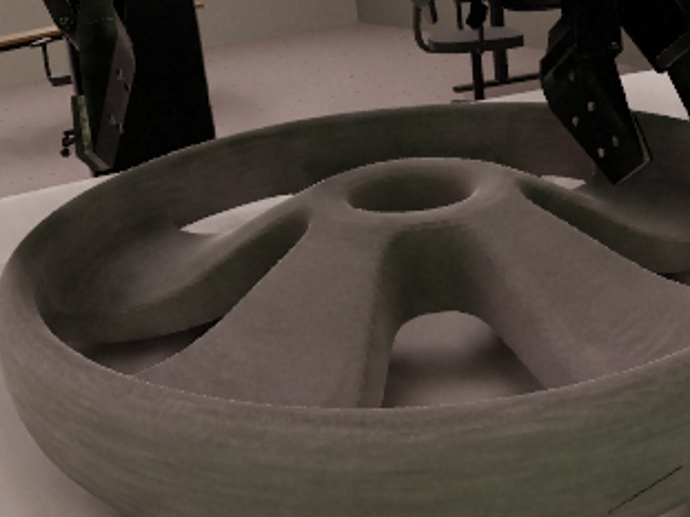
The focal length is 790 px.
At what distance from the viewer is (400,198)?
0.977 feet

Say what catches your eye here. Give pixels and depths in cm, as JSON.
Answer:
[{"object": "gray spoked wheel", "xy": [187, 458], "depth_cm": 15.6}]

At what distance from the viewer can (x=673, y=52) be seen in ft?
1.09

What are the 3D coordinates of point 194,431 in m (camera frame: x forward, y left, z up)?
(0.155, 0.030, -0.035)

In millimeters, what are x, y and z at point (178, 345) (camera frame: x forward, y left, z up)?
(284, 61, -32)

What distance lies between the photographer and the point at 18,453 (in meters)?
0.22

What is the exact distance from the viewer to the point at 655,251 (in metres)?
0.28

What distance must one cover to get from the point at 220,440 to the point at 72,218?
0.576 ft

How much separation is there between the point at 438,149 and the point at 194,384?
0.729 feet

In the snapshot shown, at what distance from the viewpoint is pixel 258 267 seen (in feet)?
0.92

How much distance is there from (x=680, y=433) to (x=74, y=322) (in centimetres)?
20.8

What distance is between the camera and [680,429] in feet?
0.49

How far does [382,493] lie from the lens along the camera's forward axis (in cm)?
14.6

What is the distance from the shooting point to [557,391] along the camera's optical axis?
0.487ft

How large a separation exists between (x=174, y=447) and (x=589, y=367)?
11.2 centimetres
